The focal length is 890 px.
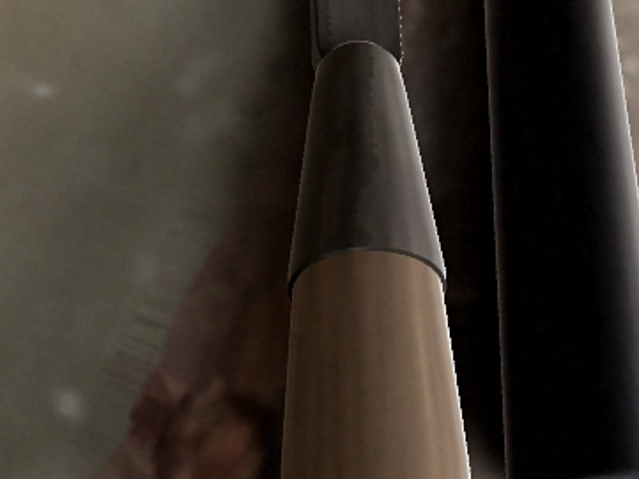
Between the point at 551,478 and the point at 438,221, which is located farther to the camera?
the point at 438,221

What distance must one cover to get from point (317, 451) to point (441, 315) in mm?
30

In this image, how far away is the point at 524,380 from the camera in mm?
143

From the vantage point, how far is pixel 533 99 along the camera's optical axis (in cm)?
16.7

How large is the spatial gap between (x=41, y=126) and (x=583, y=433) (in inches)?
4.34

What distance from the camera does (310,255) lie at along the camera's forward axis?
0.459 feet

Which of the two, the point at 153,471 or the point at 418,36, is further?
the point at 418,36

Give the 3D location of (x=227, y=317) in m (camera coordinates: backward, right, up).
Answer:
(-0.157, -0.016, -0.014)

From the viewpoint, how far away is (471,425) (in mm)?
156

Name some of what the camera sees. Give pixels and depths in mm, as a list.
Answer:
- chisel (381, 382): 123 mm

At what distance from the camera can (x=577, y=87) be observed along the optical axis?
16.7 centimetres

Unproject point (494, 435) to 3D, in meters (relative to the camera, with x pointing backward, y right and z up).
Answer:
(-0.156, 0.030, -0.034)

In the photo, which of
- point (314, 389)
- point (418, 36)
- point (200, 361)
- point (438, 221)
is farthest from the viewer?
point (418, 36)

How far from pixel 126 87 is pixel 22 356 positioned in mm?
59

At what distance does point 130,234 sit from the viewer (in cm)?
16.1

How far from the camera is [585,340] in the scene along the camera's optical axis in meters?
0.14

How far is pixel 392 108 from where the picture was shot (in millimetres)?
158

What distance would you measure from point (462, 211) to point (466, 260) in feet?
0.04
